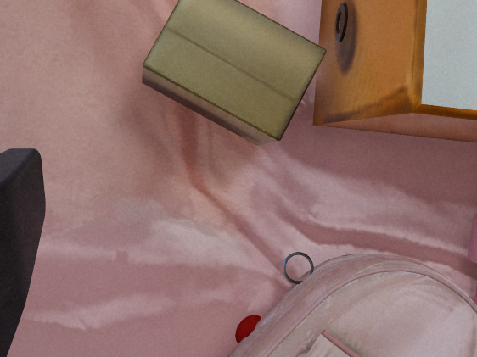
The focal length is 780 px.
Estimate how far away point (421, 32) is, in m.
0.23
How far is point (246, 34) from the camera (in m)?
0.29
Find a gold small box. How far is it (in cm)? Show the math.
Position in the image: (253, 57)
Opposite edges: (163, 27), (300, 101)
Size in pixels = sqrt((300 - 163)^2 + (101 - 27)^2) = 156 px
Real size ≈ 5.8 cm
Depth = focal length * real size / size in pixels = 780 * 5.8 / 156 = 29.0 cm
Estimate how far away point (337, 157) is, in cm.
34.5
